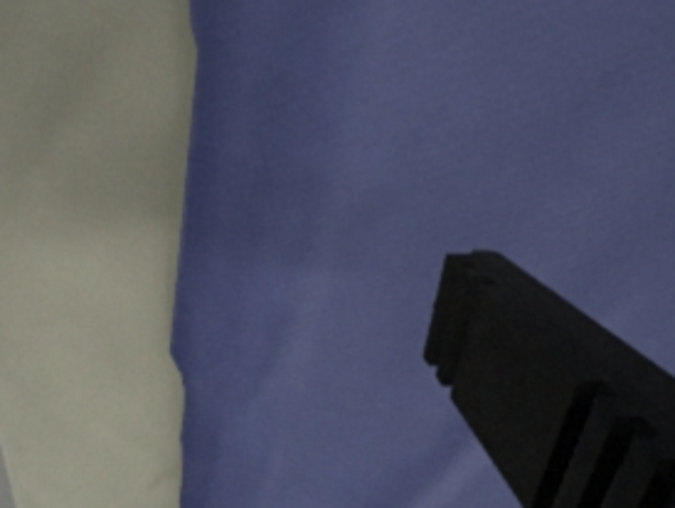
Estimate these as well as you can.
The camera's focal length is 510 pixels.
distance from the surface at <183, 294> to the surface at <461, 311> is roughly 50 mm
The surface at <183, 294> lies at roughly 93 mm from the camera.
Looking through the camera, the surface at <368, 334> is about 102 mm away.
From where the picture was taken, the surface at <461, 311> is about 68 mm away.
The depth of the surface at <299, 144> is 76 mm.
